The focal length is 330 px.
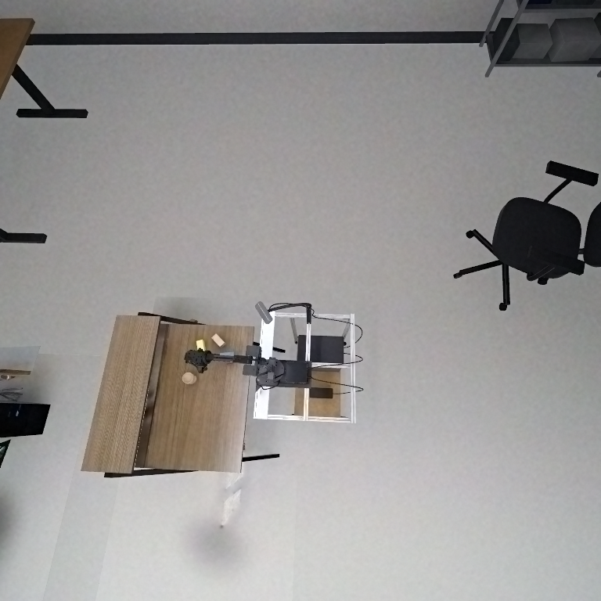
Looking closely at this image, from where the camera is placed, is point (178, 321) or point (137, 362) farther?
point (178, 321)

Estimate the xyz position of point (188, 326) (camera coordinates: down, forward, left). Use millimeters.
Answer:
(127, 1582, 543)

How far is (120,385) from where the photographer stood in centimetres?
137.0

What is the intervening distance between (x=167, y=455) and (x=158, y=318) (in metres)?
0.586

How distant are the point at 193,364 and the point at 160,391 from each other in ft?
0.979

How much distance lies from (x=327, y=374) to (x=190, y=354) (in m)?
1.021

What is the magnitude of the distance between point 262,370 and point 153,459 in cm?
59.5

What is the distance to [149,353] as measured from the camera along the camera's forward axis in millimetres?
1410

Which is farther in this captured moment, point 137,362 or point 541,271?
point 541,271

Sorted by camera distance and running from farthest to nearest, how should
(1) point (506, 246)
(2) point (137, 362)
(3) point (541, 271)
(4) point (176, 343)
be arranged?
(1) point (506, 246) > (3) point (541, 271) > (4) point (176, 343) > (2) point (137, 362)

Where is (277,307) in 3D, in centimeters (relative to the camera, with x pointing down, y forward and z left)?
(2.9, 126.9, 9.0)

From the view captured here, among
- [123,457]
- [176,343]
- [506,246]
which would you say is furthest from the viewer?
[506,246]

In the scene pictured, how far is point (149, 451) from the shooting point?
4.611ft

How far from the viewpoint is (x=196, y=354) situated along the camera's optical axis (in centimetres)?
121.2

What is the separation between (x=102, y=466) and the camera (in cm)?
127.1

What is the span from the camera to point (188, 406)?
4.795 feet

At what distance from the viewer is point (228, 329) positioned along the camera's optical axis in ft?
5.158

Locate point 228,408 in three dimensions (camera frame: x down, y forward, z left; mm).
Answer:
(481, 1453, 322)

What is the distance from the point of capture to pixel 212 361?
152.3 centimetres

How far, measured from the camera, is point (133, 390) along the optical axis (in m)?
1.362

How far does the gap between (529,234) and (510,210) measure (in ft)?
0.612

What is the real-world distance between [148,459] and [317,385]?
0.981 metres

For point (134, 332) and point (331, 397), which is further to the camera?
point (331, 397)
